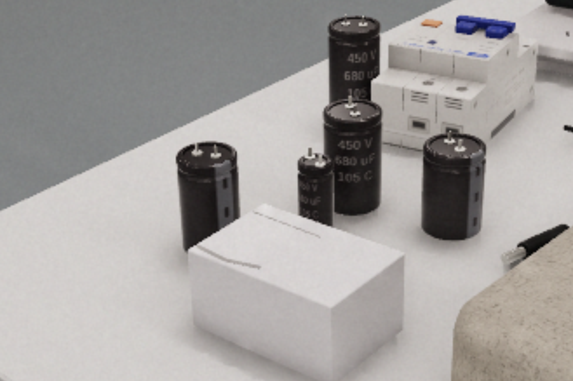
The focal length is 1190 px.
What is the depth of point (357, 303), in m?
0.487
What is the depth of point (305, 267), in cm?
50.0
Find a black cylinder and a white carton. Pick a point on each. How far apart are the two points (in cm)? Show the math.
Black cylinder: pixel (464, 180), depth ≈ 56.9 cm
White carton: pixel (300, 274), depth ≈ 49.6 cm
Difference in the image plane ≈ 9.7 cm
Depth difference = 56.9 − 49.6 = 7.3 cm
Total distance = √(difference in the image plane² + depth difference²) = √(9.7² + 7.3²) = 12.1 cm
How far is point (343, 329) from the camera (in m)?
0.485
